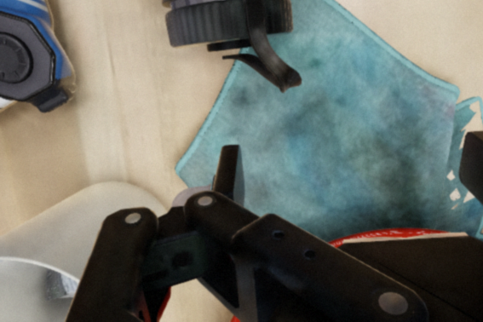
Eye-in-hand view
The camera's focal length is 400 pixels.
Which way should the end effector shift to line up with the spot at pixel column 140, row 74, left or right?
Left
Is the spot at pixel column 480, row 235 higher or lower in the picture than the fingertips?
Lower
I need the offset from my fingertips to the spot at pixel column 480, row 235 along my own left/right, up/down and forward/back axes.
Right: 118 mm, then down: 105 mm, then forward: 71 mm
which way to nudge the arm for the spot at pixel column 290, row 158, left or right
Left
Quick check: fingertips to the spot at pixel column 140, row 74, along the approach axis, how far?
102 mm
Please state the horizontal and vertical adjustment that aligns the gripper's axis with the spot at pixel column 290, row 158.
Left: 16 mm, then down: 48 mm
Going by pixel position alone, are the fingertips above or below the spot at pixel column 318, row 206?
Above
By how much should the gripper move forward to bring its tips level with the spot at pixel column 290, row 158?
83 mm
